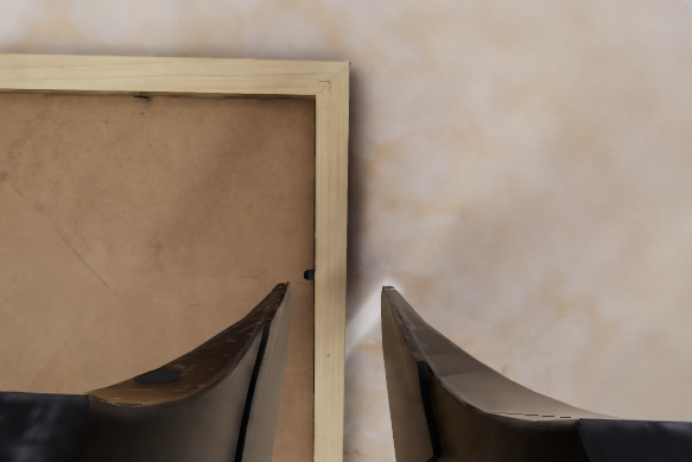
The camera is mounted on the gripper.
- What's the remaining forward stroke to pixel (668, 163) (centimetres)? Return JSON.
- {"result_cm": 8.3}
- What's the remaining forward stroke to pixel (373, 277) (centimetres)? Return JSON.
- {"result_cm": 3.3}
- Is pixel (373, 277) left or right of the gripper, and by how much (centimetres)? Return JSON. Use signs: + is right.
- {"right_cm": 1.8}
- Pixel (668, 163) right of the gripper? Return JSON.
- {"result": true}
